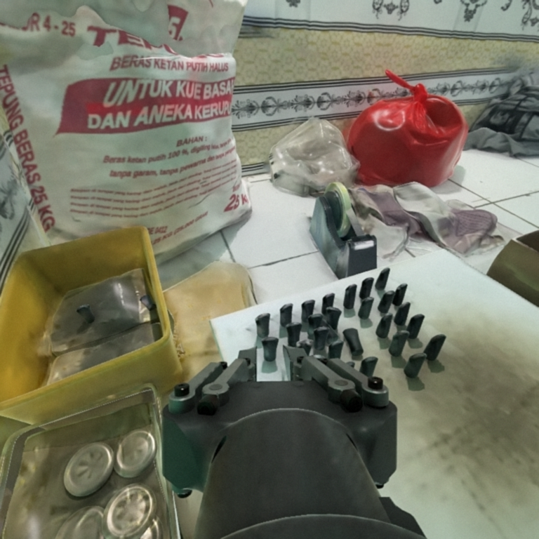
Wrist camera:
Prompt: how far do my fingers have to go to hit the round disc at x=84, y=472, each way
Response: left 154 mm / down 106 mm / forward 12 mm

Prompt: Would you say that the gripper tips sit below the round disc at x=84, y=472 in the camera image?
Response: no

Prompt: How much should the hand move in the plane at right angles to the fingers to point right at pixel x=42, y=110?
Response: left 254 mm / up 241 mm

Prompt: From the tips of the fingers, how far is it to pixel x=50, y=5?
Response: approx. 392 mm

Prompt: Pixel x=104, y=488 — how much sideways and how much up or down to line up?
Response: left 135 mm / down 117 mm

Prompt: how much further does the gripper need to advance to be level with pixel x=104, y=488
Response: approx. 8 mm

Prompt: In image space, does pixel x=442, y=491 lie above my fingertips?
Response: no

